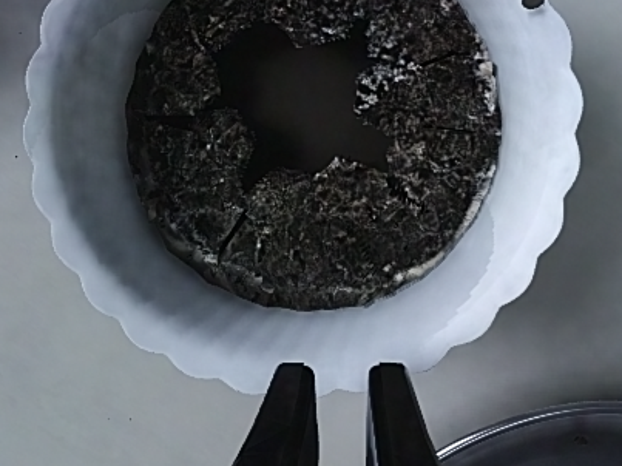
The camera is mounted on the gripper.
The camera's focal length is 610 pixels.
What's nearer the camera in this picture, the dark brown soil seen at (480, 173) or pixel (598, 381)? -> the dark brown soil seen at (480, 173)
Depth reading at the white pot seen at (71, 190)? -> 13.7 cm
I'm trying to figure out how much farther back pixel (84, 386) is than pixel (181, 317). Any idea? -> 9.8 cm
